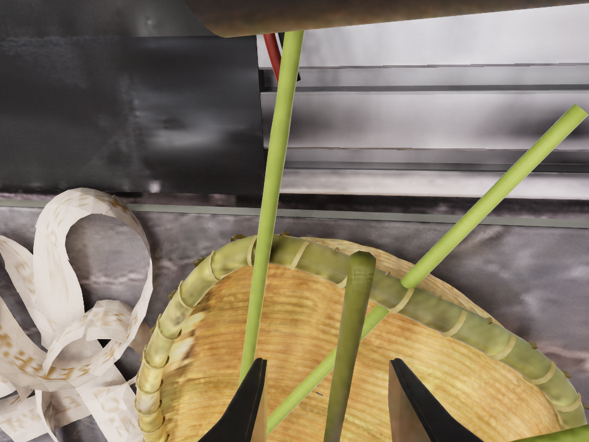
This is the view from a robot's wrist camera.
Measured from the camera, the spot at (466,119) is 19.0 cm away.
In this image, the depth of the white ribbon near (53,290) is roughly 24.1 cm.
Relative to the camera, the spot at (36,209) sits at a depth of 23.4 cm.
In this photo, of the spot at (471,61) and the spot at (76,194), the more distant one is the spot at (76,194).
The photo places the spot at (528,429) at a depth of 21.7 cm.
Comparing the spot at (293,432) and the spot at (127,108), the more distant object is the spot at (293,432).
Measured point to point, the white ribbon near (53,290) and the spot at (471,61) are 20.1 cm apart.
